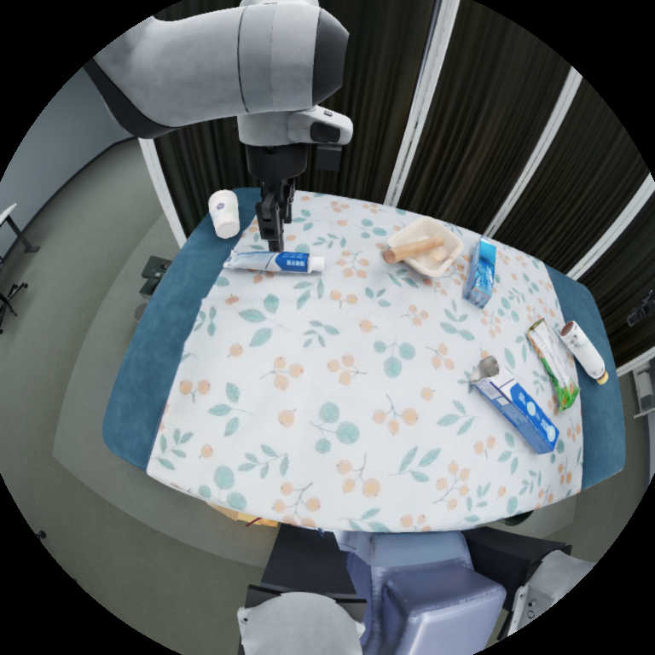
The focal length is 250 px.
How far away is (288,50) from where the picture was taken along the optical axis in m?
0.07

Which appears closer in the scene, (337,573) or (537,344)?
(337,573)

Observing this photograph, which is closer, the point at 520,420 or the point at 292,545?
the point at 520,420

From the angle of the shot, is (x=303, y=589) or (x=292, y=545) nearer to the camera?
(x=303, y=589)

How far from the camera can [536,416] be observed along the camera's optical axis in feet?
0.98

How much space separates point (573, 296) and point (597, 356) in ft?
0.94

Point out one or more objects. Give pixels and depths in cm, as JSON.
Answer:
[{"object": "brown wooden rolling pin", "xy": [437, 242], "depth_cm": 48.7}, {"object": "blue toothpaste box", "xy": [530, 414], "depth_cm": 30.0}, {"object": "green snack bag", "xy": [535, 333], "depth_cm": 42.8}, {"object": "white cup", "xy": [224, 216], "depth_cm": 44.7}, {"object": "white bottle", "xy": [576, 335], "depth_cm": 38.9}]

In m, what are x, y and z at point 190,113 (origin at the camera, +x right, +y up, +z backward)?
(-0.093, 0.146, -0.104)

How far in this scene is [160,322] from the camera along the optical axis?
38.1 cm

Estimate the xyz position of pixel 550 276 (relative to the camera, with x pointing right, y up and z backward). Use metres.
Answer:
(0.723, 0.164, -0.557)

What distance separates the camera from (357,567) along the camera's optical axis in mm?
396

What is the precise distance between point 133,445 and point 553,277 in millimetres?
1148

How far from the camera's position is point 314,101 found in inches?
4.71

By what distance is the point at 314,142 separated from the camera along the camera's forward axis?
0.21 meters

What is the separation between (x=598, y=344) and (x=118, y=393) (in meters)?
1.26

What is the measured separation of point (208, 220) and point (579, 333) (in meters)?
0.97

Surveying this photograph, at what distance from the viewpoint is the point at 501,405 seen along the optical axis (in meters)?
0.33

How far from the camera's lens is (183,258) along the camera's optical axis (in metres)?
0.45
